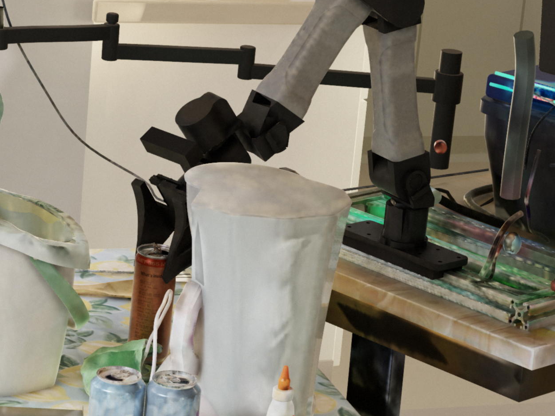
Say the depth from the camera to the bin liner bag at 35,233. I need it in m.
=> 3.08 meters
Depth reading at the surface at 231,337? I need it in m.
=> 2.86 meters
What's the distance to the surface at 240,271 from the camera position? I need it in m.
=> 2.82 meters
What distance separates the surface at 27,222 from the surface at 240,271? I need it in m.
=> 0.40 meters
